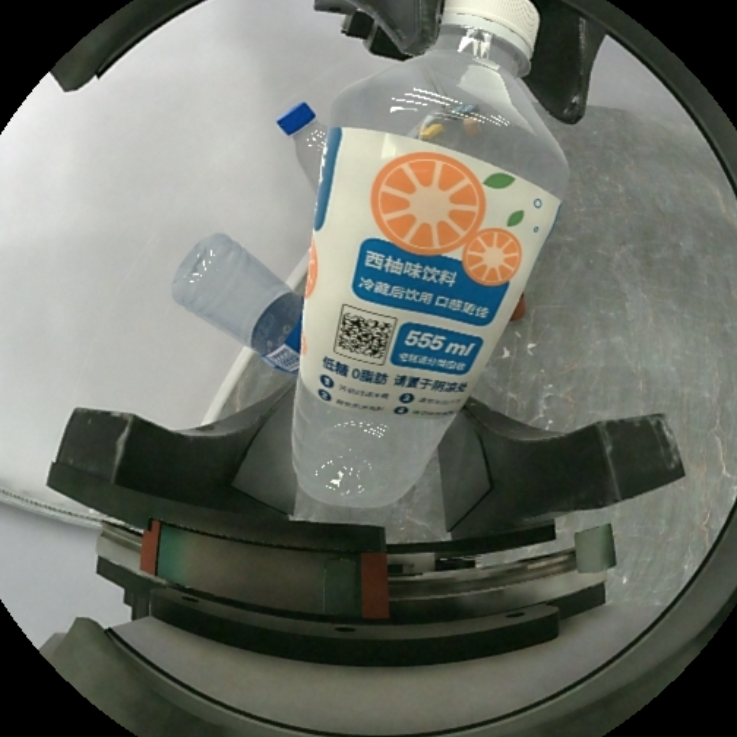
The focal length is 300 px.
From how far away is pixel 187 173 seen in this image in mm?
313

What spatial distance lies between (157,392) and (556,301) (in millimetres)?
557

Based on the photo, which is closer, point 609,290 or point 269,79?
point 609,290

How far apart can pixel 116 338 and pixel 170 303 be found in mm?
101

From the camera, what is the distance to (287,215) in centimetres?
45.7

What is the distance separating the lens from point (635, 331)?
194mm

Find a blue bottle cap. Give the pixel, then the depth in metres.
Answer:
(287, 117), 0.170 metres

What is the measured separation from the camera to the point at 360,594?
25mm

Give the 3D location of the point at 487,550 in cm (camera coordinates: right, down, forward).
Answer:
(3.2, 4.9, 6.6)

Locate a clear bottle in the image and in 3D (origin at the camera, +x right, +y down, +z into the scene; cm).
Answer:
[452, 261], at (1.7, -2.2, 5.8)

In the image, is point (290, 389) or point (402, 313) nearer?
point (402, 313)

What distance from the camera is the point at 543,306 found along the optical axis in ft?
0.830

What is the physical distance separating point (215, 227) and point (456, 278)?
451mm

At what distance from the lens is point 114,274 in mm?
297

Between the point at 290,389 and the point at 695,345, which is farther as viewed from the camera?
the point at 695,345

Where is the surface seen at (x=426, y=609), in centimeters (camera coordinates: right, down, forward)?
(0.7, 2.9, 2.8)

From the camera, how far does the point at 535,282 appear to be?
10.45 inches

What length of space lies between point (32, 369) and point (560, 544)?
640 millimetres

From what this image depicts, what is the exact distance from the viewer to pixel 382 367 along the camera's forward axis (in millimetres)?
75
